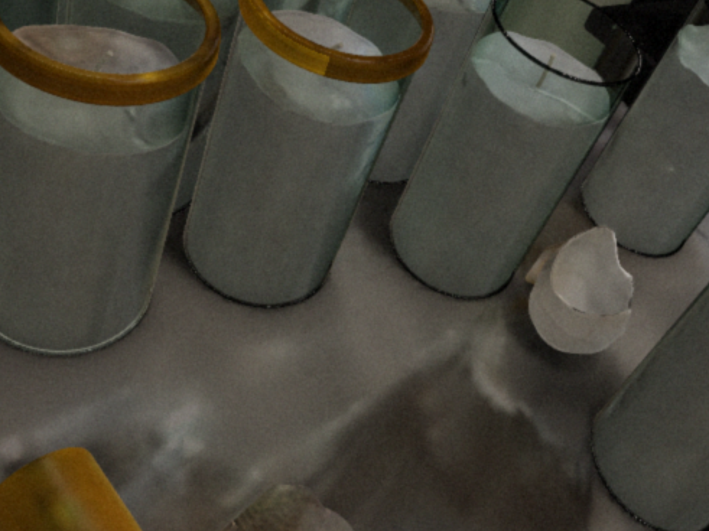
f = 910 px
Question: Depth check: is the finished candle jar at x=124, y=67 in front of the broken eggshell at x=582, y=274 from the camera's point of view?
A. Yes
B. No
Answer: A. Yes

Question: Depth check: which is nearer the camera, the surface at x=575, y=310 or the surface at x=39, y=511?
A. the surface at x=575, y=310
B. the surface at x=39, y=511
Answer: B. the surface at x=39, y=511

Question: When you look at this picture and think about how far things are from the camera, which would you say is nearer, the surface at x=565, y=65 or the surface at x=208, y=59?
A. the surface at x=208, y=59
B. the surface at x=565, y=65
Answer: A. the surface at x=208, y=59

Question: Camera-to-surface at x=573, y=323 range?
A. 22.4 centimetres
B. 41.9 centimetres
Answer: B. 41.9 centimetres

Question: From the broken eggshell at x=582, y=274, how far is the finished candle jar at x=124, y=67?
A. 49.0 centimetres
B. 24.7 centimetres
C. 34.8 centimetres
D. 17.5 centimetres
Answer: B. 24.7 centimetres

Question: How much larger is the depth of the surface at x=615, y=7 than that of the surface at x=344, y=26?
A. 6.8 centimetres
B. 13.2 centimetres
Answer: B. 13.2 centimetres

